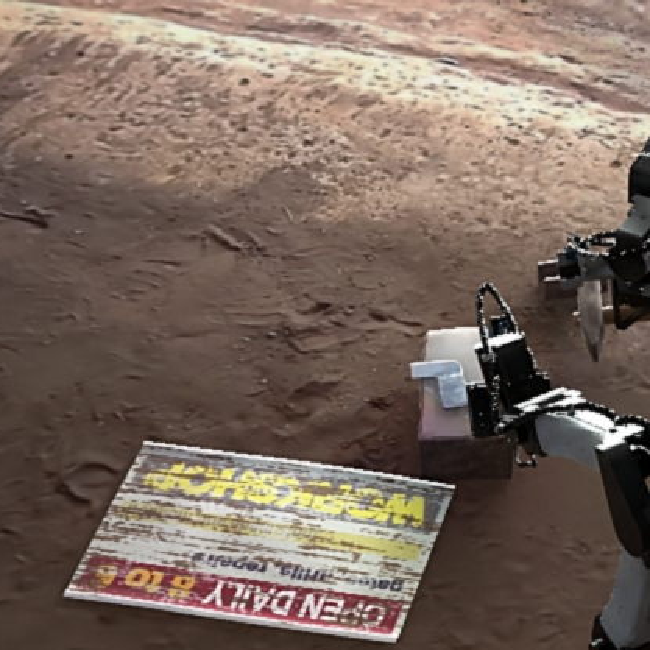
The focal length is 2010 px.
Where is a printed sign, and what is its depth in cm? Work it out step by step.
Location: (172, 557)
Endpoints: (104, 517), (426, 564)
Size in pixels = √((426 − 104)² + (564 − 517)²) = 325 px
True size ≈ 45.4 cm
Distance = focal length × true size ÷ size in pixels = 2010 × 45.4 ÷ 325 = 280.8 cm
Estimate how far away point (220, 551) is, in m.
2.669
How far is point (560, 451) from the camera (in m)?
2.289
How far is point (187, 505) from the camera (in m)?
2.736
